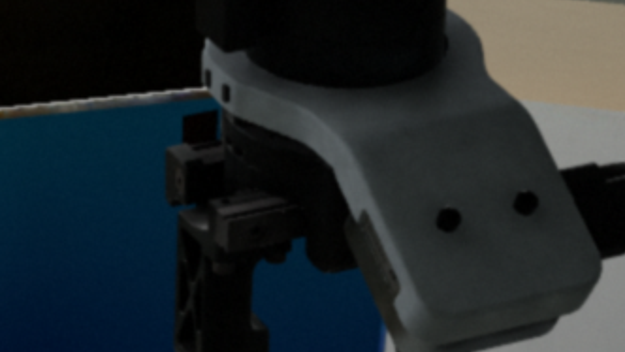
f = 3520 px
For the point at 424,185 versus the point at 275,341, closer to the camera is the point at 424,185.
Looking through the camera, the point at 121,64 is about 123.6 cm away.
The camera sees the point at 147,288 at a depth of 116.2 cm.
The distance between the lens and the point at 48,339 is 116.0 cm.
